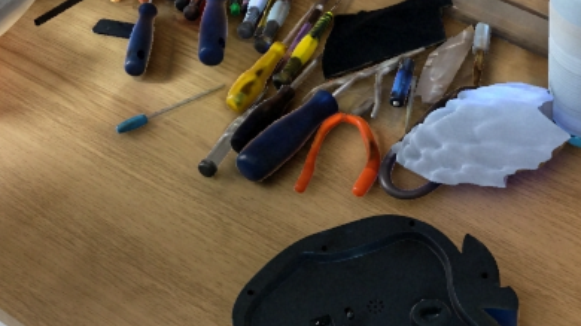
In this picture, how far from the camera is the long navy handled screwdriver near [149, 9]? Round it. Say it as you would aloud. -> One hundred fifteen centimetres
What's the camera depth reading for pixel [428, 192]? Round it. Say it as you would aloud. -> Ninety-nine centimetres
Estimate the camera's range to pixel [309, 308]. Round it. Say it as you would aloud. -> Eighty-eight centimetres
How much distance separates the camera from pixel [335, 64]? Round it. Say it as you would aloud. -> One hundred nine centimetres
Depth reading at pixel [268, 146]? Round it. Say it as you would aloud. -> One hundred one centimetres
Please tell me the depth of pixel [423, 240] as seen from the camera. Round it. Say it as you would aloud. -> Ninety centimetres
